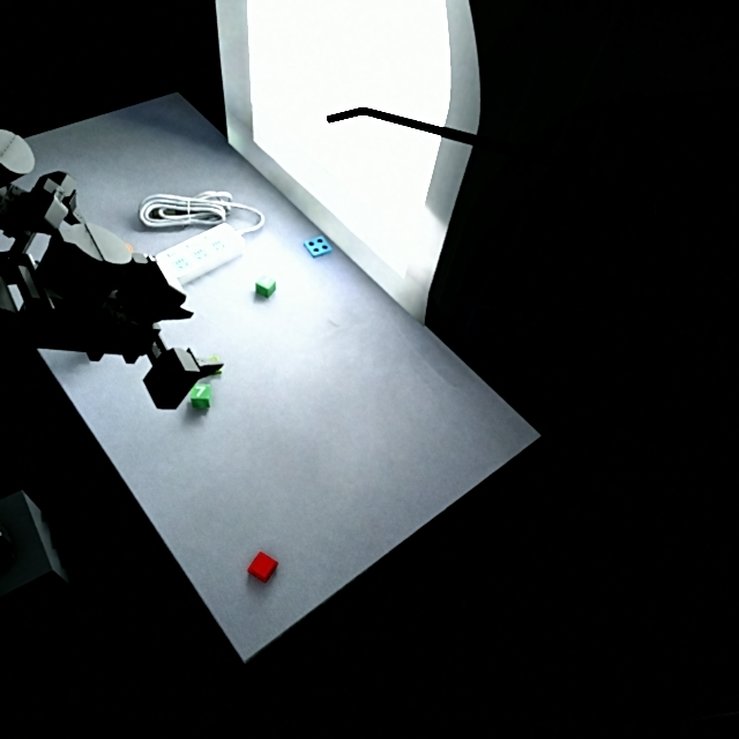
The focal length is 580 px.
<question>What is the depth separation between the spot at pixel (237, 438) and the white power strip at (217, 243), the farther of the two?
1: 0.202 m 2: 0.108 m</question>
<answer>1</answer>
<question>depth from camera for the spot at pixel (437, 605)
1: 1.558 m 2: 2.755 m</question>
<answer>1</answer>
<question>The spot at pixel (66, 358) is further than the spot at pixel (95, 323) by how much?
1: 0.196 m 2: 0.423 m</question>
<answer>2</answer>
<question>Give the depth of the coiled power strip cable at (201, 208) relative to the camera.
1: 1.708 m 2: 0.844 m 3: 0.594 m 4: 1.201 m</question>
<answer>4</answer>
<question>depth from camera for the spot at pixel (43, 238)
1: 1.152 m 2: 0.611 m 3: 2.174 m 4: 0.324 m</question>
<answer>1</answer>
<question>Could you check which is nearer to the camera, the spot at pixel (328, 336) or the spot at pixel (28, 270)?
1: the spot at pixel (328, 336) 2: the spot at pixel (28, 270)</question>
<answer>2</answer>
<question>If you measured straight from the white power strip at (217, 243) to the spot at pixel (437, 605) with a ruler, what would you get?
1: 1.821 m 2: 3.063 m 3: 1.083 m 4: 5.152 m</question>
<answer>3</answer>
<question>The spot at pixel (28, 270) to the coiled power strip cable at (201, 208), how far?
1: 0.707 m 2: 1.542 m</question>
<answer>1</answer>
